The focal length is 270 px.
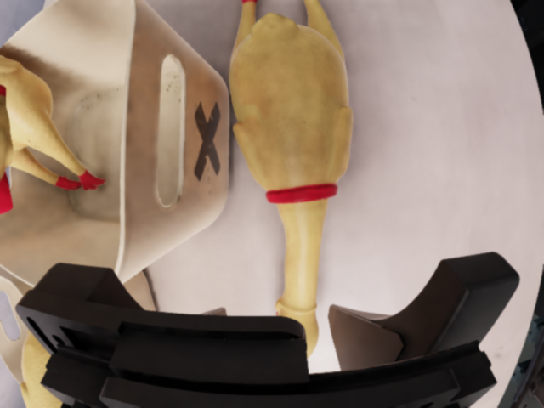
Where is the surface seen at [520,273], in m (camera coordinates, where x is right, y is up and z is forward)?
(0.254, -0.071, 0.183)

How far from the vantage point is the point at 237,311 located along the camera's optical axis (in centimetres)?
25.1

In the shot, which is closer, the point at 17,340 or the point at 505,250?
the point at 505,250

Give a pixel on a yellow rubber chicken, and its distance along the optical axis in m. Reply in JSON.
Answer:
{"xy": [267, 84], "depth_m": 0.145}

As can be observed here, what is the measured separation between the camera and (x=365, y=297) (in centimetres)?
22.2

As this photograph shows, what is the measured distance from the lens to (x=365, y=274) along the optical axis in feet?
0.72

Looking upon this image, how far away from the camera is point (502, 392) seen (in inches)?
7.67

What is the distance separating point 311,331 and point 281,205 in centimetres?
9.9

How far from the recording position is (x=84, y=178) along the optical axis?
0.748ft

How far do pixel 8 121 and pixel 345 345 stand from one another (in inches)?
7.08

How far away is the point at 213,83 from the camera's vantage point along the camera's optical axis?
17.7 centimetres

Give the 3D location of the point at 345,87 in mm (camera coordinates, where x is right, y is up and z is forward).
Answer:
(49, 78, 162)

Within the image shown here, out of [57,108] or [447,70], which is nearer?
[447,70]

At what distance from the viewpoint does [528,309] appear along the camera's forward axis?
0.598 feet

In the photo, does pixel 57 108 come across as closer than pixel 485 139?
No

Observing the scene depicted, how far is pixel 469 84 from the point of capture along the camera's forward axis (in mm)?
176

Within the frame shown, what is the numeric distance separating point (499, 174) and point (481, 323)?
8.41 inches

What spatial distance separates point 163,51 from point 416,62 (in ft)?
0.66
